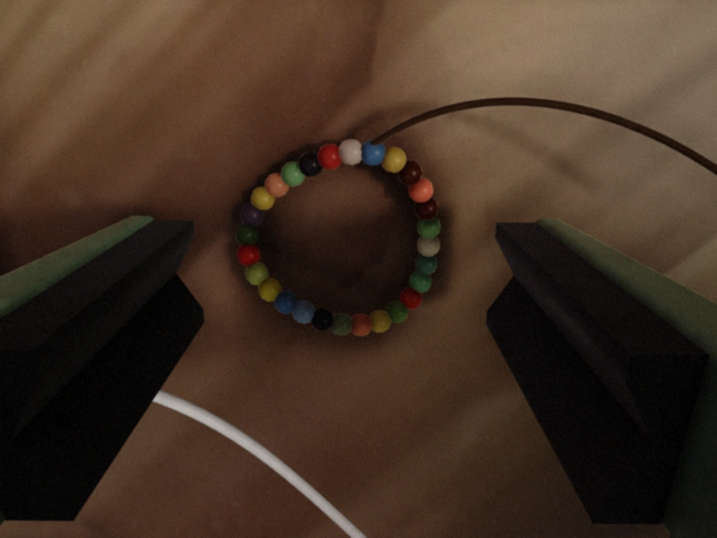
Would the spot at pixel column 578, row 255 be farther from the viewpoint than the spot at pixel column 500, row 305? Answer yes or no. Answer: No
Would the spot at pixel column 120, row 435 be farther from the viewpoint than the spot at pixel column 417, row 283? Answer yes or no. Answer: No
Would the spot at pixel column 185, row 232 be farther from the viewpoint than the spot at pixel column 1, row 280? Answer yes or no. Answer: Yes
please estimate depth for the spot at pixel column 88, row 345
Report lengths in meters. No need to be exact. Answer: 0.06m.
